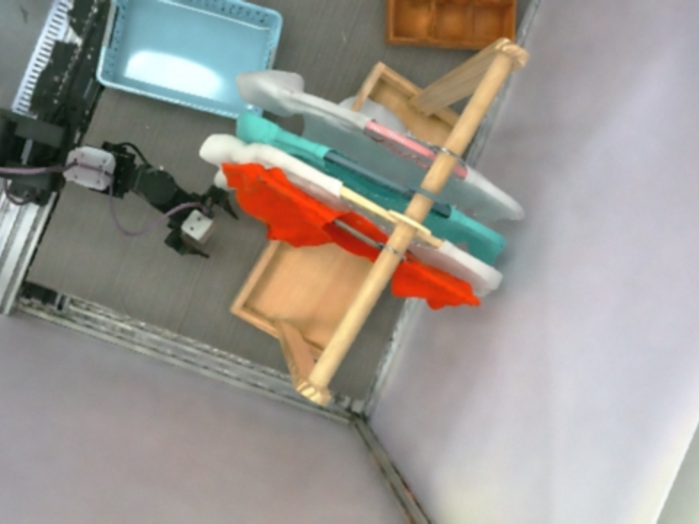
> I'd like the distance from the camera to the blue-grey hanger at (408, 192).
42.3 inches
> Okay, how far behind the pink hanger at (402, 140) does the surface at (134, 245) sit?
16.9 inches
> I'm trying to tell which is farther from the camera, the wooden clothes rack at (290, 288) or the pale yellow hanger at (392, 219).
the wooden clothes rack
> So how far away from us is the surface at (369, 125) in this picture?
42.4 inches
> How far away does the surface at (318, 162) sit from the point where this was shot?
43.3 inches
